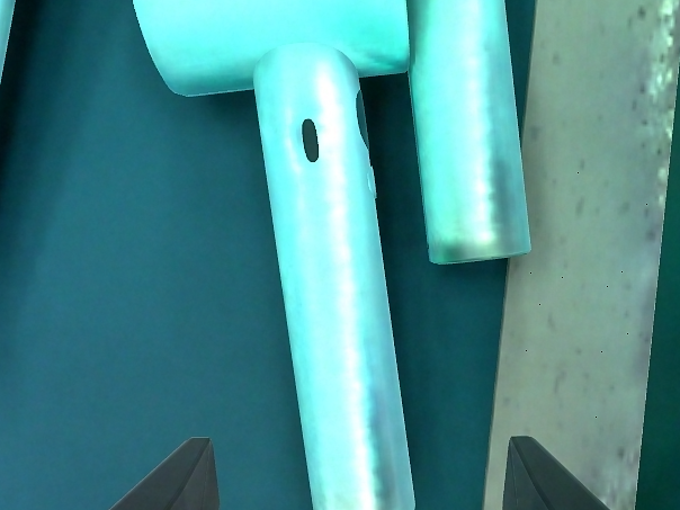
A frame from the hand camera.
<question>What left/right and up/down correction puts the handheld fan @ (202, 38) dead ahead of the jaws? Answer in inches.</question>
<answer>Left by 1.2 inches / up by 1.4 inches</answer>
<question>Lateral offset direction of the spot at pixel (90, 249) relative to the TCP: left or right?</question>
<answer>Left</answer>
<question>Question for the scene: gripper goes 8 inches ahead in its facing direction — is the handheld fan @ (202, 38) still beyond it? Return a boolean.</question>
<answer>False</answer>
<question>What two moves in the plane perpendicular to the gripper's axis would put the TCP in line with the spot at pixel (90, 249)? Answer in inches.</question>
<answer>Left by 2.6 inches / down by 0.8 inches</answer>
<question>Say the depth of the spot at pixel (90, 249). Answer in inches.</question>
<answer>Around 8.4 inches</answer>
